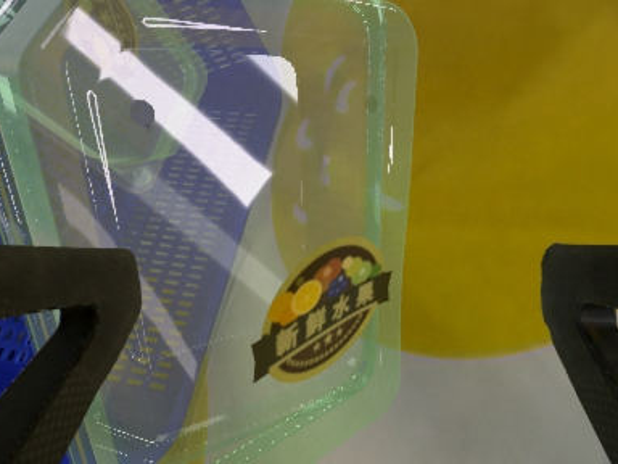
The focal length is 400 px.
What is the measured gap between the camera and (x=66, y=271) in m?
0.07

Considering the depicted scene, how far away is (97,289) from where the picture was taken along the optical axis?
7.4 cm

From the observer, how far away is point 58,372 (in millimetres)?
68

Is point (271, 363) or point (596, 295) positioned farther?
point (271, 363)

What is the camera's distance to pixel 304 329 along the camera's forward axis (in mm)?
127

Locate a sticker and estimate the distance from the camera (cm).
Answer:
(303,314), 12.5 cm

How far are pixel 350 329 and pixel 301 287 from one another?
0.111ft

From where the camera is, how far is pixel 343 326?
141mm

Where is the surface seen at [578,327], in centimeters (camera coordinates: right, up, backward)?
(4.8, -1.7, -6.6)

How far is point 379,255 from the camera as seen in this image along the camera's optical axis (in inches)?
5.56

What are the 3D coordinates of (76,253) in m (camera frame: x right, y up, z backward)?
(-0.037, -0.003, -0.069)

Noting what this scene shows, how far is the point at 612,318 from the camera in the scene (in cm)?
6.5

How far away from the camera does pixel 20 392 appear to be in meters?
0.07

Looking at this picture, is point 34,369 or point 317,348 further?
point 317,348

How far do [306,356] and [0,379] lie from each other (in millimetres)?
259

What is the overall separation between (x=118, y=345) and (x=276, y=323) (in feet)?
0.15

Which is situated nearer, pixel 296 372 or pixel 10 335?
pixel 296 372

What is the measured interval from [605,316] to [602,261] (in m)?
0.01
